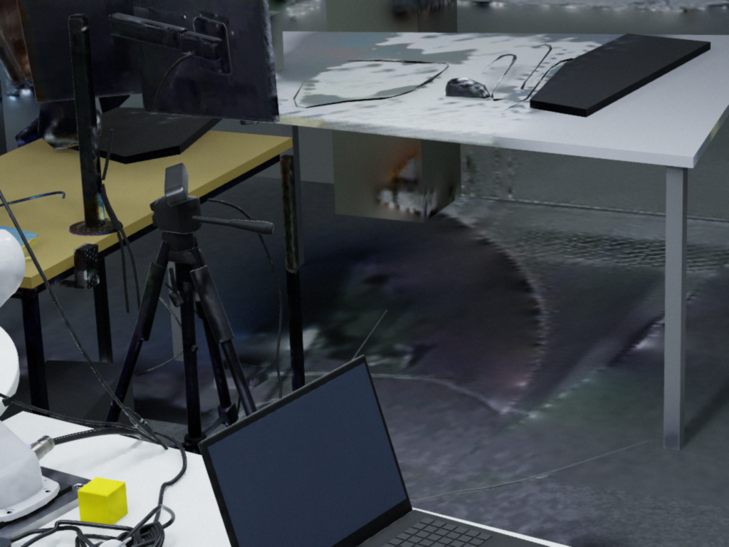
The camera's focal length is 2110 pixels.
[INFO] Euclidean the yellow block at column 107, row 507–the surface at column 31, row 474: 0.13m
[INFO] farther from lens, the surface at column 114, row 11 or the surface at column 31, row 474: the surface at column 114, row 11
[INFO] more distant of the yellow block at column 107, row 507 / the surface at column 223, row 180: the surface at column 223, row 180
